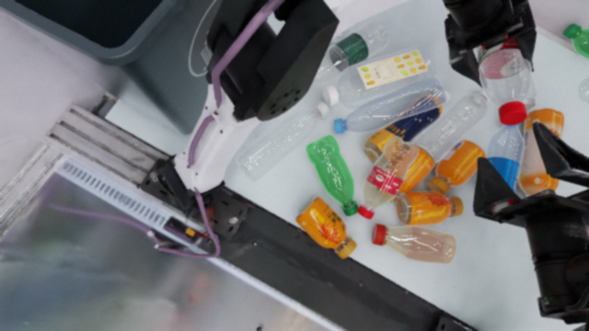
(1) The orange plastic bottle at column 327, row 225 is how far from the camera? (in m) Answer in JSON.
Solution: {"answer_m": 0.572}
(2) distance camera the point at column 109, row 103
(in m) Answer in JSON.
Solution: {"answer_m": 0.671}
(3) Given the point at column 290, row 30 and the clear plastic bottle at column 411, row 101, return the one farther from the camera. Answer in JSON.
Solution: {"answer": "clear plastic bottle at column 411, row 101"}
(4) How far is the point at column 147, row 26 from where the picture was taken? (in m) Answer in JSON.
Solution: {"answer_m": 0.321}
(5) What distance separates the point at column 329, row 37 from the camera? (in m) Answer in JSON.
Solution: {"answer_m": 0.251}
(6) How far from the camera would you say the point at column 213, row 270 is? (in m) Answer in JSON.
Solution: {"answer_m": 0.601}
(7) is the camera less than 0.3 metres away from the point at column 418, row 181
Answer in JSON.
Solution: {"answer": false}
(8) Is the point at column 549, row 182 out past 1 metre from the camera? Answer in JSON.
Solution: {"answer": false}
